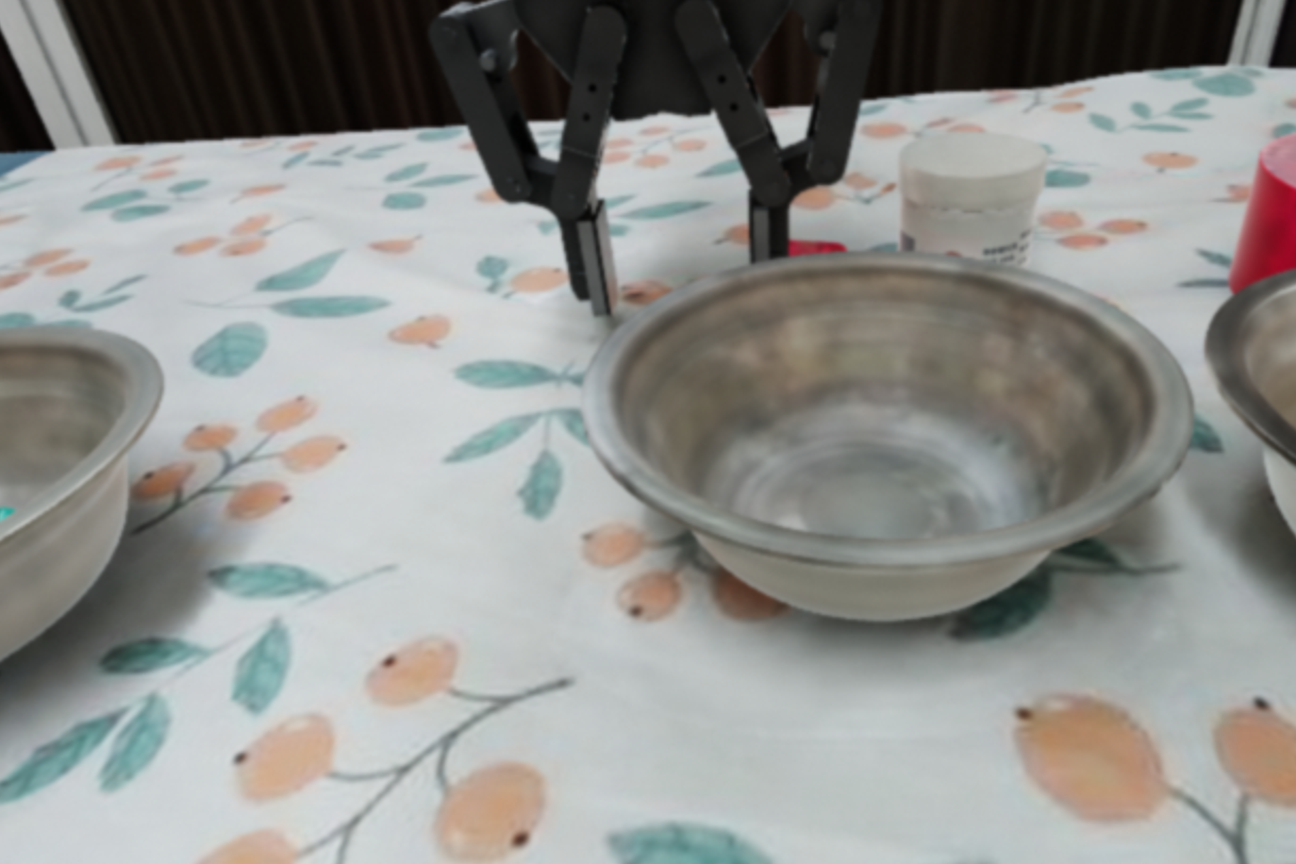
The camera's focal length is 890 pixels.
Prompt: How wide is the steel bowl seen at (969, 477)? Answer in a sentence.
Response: The breadth of the steel bowl seen at (969, 477) is about 0.122 meters.

